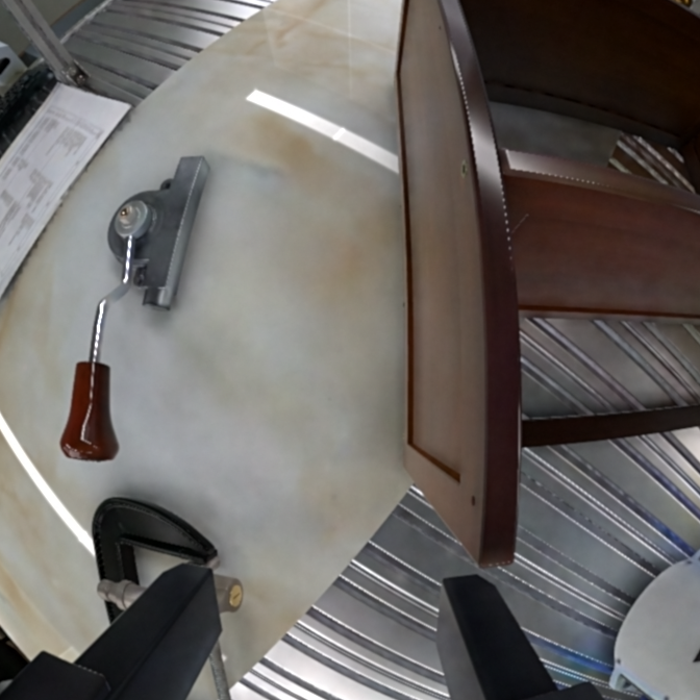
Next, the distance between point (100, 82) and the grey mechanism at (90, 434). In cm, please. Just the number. 50.4
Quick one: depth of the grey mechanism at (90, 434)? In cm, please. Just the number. 21.3
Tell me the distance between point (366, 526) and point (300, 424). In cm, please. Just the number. 9.8
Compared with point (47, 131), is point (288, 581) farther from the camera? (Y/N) N
